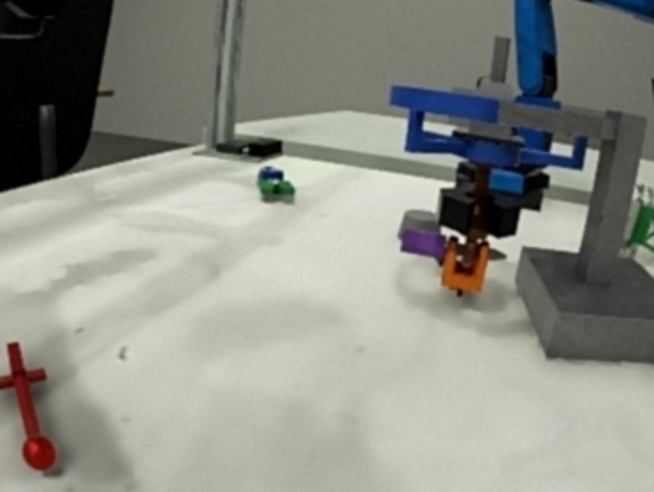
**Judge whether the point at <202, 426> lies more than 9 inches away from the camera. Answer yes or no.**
No

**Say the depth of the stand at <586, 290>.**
Its depth is about 9.0 inches.

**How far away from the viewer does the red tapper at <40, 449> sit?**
4.9 inches, roughly.

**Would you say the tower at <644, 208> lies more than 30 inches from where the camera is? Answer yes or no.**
No

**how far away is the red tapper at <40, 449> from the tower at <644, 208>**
I'd say 16.0 inches.

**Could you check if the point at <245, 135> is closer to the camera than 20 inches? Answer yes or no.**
No

